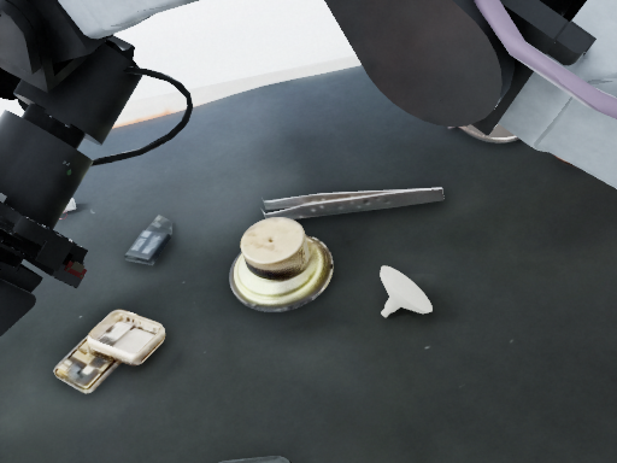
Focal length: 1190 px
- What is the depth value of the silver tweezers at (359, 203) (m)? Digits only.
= 0.761
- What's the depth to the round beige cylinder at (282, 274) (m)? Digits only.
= 0.712
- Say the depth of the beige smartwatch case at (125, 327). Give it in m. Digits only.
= 0.723
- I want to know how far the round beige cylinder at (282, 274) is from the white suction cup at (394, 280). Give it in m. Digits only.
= 0.070
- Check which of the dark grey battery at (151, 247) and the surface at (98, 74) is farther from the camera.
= dark grey battery at (151, 247)
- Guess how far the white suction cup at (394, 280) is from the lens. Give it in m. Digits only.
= 0.687
